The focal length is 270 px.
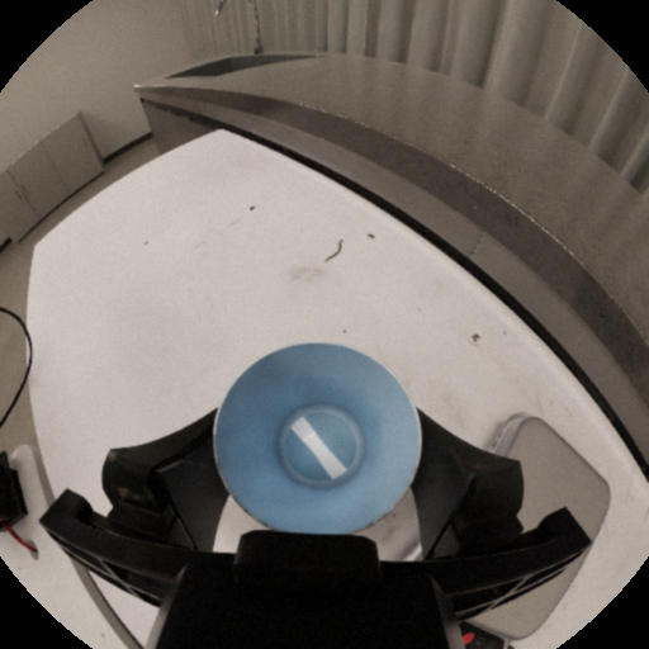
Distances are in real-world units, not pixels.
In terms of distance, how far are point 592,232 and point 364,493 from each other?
0.951 ft

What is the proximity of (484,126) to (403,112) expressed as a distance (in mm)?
123

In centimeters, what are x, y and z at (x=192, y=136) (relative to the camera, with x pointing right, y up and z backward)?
(-44.4, 63.1, -69.6)

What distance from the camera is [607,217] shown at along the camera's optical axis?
18.1 centimetres

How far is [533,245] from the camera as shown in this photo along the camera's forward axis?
0.555 feet

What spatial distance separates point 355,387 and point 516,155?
1.045ft

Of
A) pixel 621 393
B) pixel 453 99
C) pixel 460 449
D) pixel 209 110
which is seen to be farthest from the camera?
pixel 209 110

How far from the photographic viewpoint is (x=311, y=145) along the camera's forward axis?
13.15 inches

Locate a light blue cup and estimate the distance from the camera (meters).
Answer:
(282, 415), 0.154 meters

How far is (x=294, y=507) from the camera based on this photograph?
0.102 metres

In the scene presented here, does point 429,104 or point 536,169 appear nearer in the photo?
point 536,169

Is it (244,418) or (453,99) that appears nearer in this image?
(244,418)

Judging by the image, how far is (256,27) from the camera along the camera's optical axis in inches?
27.03

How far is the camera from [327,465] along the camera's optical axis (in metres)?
0.152

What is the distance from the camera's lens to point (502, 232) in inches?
7.40

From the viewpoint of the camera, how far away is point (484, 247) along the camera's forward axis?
0.757ft

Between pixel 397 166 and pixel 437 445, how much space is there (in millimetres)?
253

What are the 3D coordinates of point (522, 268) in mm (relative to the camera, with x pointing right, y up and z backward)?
(184, 52, -205)
